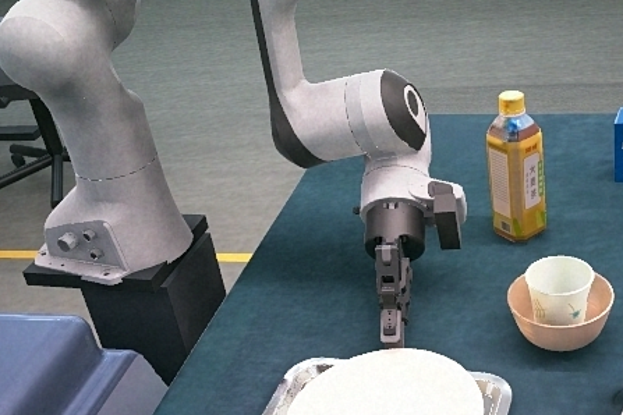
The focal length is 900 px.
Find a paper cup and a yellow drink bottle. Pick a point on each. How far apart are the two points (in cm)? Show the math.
Paper cup: at (567, 297), depth ≈ 97.8 cm
Yellow drink bottle: at (513, 183), depth ≈ 117.1 cm
Difference in the image plane ≈ 14.1 cm
Depth difference = 117.1 − 97.8 = 19.3 cm
Straight-line distance = √(difference in the image plane² + depth difference²) = √(14.1² + 19.3²) = 23.9 cm
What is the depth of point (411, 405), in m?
0.960
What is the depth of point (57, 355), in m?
1.089
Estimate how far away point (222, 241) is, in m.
2.784
